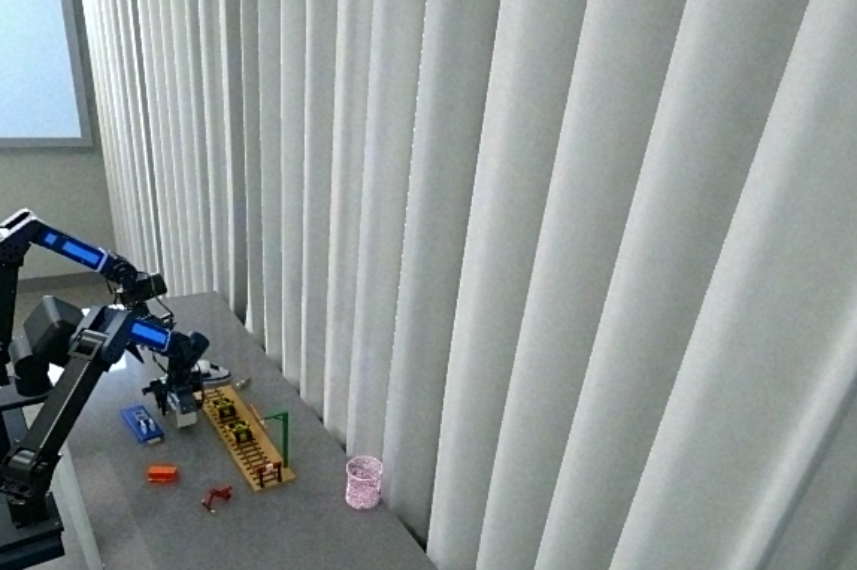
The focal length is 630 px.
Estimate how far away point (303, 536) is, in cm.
147.4
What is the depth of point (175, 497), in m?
1.523
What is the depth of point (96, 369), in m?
1.289
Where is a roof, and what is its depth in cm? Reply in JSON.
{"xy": [138, 421], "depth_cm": 169.8}
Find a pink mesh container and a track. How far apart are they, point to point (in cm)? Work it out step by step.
Pink mesh container: pixel (366, 493), depth ≈ 155.4 cm
Track: pixel (250, 460), depth ≈ 166.2 cm
Offset in the image plane ≈ 32.9 cm
Depth offset = 166.2 - 155.4 = 10.8 cm
Straight-line distance = √(offset in the image plane² + depth offset²) = √(32.9² + 10.8²) = 34.6 cm
